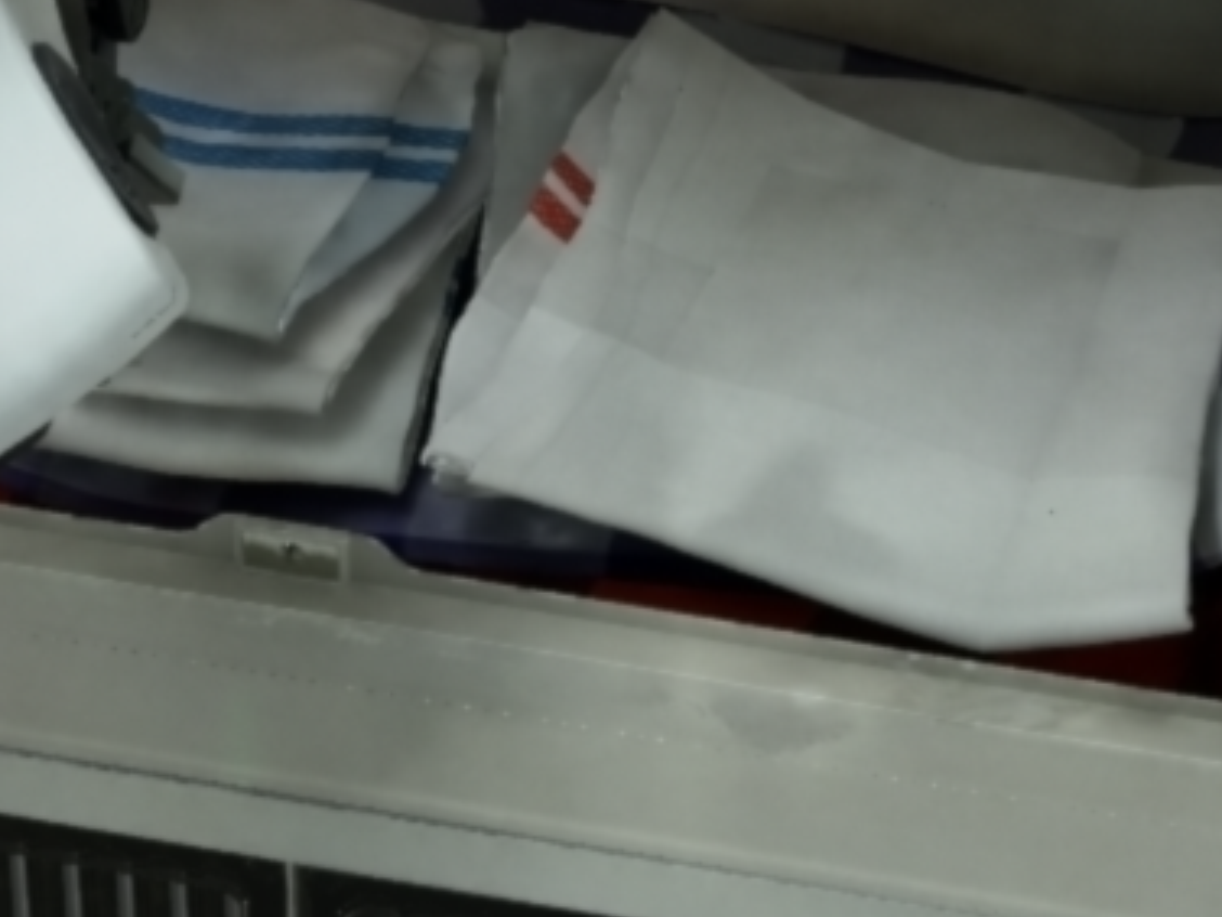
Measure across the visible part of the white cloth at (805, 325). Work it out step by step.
Actual size: about 14.8 cm
Endpoints: (507, 242), (1202, 436)
Size in pixels = sqrt((1202 - 507)^2 + (436 - 242)^2) = 722 px
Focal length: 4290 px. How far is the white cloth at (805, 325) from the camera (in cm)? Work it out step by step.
Depth = focal length * actual size / size in pixels = 4290 * 14.8 / 722 = 87.9 cm
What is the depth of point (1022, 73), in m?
1.054
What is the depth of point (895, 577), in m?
0.818
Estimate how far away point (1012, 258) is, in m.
0.896
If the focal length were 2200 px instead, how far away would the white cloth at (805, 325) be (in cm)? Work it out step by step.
Depth = focal length * actual size / size in pixels = 2200 * 14.8 / 722 = 45.1 cm
